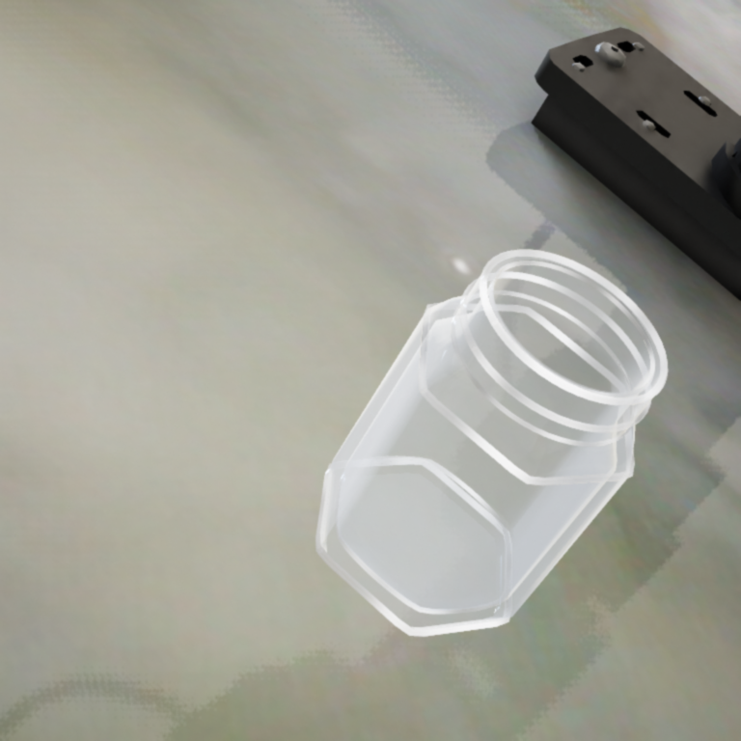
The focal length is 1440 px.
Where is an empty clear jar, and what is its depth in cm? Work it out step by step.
Location: (505, 473)
Endpoints: (359, 592), (617, 287)
Size in pixels = √((617 − 359)² + (592 − 287)²) = 399 px
Physical size ≈ 8.7 cm
Depth = focal length × physical size / size in pixels = 1440 × 8.7 / 399 = 31.4 cm
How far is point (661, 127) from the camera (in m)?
0.505
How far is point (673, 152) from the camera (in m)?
0.494
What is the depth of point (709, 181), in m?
0.490
